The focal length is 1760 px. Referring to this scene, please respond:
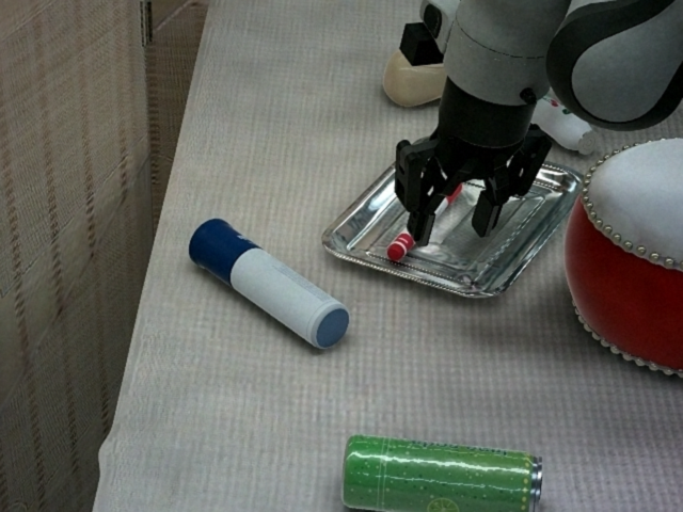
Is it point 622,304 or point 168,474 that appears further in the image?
point 622,304

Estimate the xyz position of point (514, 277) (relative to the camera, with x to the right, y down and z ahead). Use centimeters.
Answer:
(15.7, 2.0, 159.1)

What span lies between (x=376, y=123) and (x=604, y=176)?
0.394 metres

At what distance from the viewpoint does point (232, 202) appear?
172.0 centimetres

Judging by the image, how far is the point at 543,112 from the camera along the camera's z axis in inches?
72.19

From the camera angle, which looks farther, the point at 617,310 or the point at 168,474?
the point at 617,310

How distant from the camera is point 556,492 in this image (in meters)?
1.375

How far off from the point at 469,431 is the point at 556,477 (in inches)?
3.37

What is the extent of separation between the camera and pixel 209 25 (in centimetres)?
204.9

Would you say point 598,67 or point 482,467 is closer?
point 598,67

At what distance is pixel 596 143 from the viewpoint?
5.932 feet

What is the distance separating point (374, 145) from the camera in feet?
5.979

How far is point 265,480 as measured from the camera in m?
1.375

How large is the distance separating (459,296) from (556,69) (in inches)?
15.07

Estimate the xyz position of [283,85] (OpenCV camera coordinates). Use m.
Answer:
(-0.064, -0.186, 1.926)

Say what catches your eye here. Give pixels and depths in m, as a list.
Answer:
- white spray can (268,292): 1.535 m

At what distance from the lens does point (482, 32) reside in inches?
52.82

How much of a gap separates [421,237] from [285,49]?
0.568m
